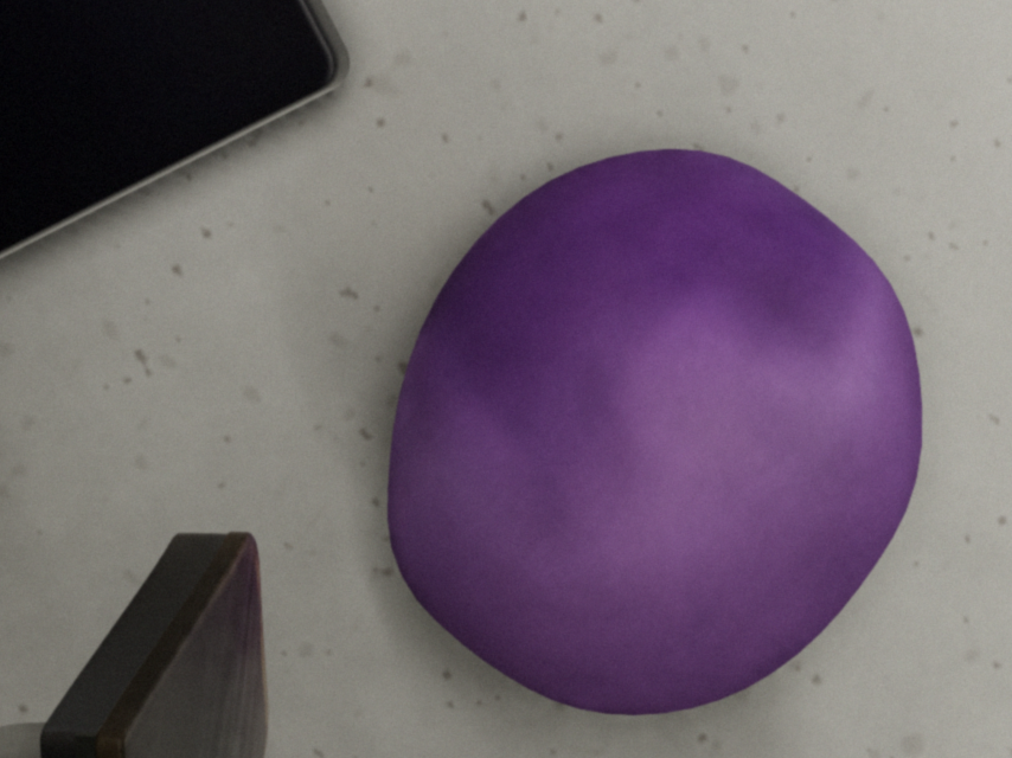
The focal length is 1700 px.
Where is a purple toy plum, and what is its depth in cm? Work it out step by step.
Position in the image: (622, 424)
Edges: (483, 659), (819, 210)
Size in pixels = sqrt((819 - 483)^2 + (659 - 210)^2) = 561 px
Physical size: about 8.1 cm
Depth = focal length * physical size / size in pixels = 1700 * 8.1 / 561 = 24.5 cm
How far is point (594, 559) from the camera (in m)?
0.230
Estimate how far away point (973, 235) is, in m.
0.288
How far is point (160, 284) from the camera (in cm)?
29.1
